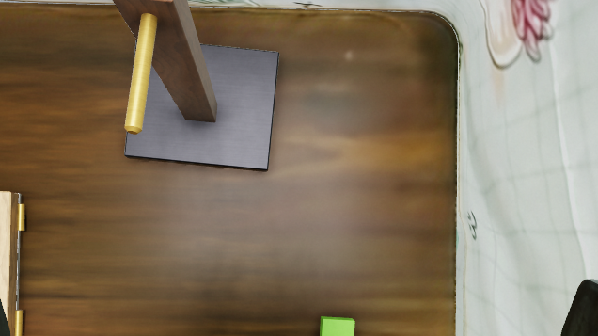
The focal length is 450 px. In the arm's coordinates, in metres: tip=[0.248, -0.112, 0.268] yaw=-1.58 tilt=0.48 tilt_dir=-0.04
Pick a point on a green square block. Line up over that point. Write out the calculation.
Green square block: at (336, 328)
Where the gripper would land: (260, 249)
Gap right in the image: about 0.063 m
Gap up in the image: about -0.065 m
Image right, in the arm's axes = (cos(yaw), sin(yaw)) = (cos(-1.58), sin(-1.58)) = (-0.009, -1.000)
Image up, in the arm's axes = (-sin(yaw), cos(yaw)) = (1.000, -0.009)
Move = gap right * image right + gap up * image up = 0.063 * (-0.009, -1.000) + (-0.065) * (1.000, -0.009) = (-0.066, -0.062) m
New position = tip + move = (0.248, -0.112) + (-0.066, -0.062) = (0.182, -0.174) m
Length of the move = sqrt((-0.066)^2 + (-0.062)^2) = 0.091 m
Lined up to begin with (within 0.02 m)? 0.091 >= 0.02, so no
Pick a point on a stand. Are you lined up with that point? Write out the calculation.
Stand: at (180, 125)
Where the gripper would land: (260, 249)
Gap right in the image: about -0.066 m
Gap up in the image: about 0.103 m
Image right, in the arm's axes = (cos(yaw), sin(yaw)) = (cos(-1.58), sin(-1.58)) = (-0.009, -1.000)
Image up, in the arm's axes = (-sin(yaw), cos(yaw)) = (1.000, -0.009)
Move = gap right * image right + gap up * image up = -0.066 * (-0.009, -1.000) + 0.103 * (1.000, -0.009) = (0.104, 0.065) m
New position = tip + move = (0.248, -0.112) + (0.104, 0.065) = (0.352, -0.047) m
Length of the move = sqrt(0.104^2 + 0.065^2) = 0.123 m
Lined up (within 0.02 m)? 0.123 >= 0.02, so no
